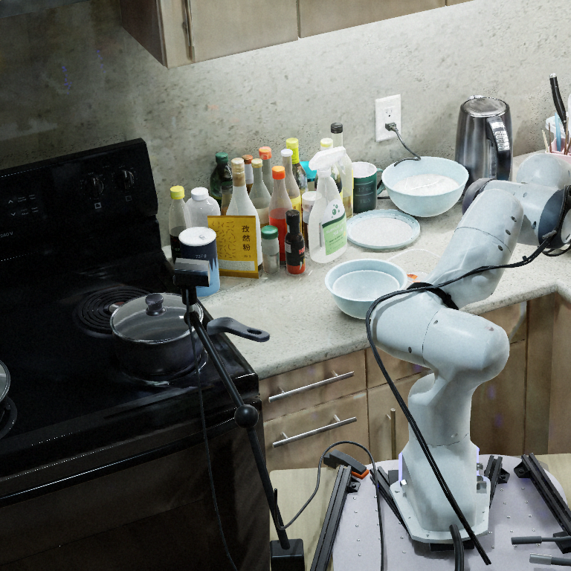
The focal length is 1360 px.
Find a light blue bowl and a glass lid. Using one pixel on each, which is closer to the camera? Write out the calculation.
Light blue bowl: at (407, 170), depth ≈ 351.7 cm
Glass lid: at (130, 317), depth ≈ 280.3 cm
Depths: 280.3 < 351.7
Closer: glass lid
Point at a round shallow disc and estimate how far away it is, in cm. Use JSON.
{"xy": [360, 229], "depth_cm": 339.4}
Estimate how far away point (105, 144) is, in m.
3.186
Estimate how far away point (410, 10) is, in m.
3.014
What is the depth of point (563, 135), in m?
3.515
